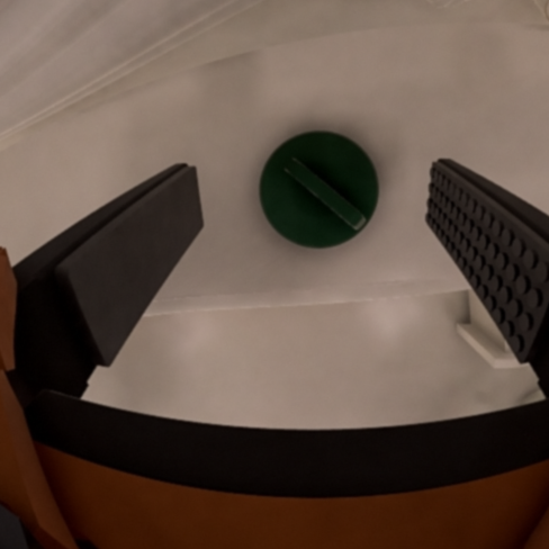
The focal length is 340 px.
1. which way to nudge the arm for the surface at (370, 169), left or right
right
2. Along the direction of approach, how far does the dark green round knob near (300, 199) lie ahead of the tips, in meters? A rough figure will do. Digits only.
0.03
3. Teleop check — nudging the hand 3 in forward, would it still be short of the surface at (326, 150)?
no
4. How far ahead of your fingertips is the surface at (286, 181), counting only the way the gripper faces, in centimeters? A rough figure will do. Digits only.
4
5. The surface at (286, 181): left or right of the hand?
left
